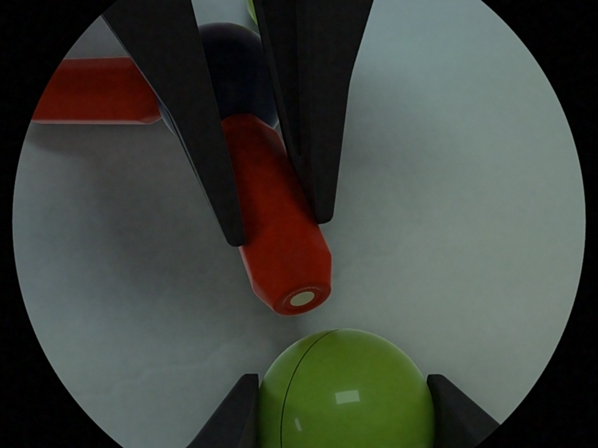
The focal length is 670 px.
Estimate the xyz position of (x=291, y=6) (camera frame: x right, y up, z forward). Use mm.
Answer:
(-2, 49, 152)

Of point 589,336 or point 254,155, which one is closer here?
point 589,336

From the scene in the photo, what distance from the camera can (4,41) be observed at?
0.017m

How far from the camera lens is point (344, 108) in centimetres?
12.9

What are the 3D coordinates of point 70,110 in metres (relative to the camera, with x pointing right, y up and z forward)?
(-0.064, 0.032, 0.187)

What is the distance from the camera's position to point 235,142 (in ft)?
0.508

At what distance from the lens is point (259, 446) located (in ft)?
0.403

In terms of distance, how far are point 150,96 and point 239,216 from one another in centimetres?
6.0

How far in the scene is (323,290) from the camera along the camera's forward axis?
14.0cm

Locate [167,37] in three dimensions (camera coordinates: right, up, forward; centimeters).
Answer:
(-2.2, 3.1, 11.0)

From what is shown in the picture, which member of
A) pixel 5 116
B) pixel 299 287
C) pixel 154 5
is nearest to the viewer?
pixel 5 116

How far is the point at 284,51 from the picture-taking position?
0.151 m

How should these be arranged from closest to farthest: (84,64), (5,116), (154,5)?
1. (5,116)
2. (154,5)
3. (84,64)

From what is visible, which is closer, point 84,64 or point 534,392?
point 534,392

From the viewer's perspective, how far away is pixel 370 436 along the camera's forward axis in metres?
0.112

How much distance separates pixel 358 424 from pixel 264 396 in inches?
0.77

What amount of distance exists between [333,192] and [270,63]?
3.6 cm

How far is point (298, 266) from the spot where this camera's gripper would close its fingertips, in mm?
28

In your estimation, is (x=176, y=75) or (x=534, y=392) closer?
(x=534, y=392)

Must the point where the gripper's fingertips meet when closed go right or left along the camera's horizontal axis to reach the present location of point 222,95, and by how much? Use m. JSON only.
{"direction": "left", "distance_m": 0.027}

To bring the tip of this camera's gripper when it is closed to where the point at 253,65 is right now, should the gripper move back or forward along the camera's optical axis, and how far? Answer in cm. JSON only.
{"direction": "forward", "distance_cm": 2.9}

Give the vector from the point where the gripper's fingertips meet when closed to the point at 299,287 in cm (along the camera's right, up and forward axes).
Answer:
(-0.8, 2.2, 0.1)

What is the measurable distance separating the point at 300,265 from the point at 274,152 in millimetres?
31

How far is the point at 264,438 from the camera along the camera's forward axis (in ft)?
0.394

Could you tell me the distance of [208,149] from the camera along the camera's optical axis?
4.92 inches

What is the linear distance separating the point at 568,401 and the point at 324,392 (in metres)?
0.101
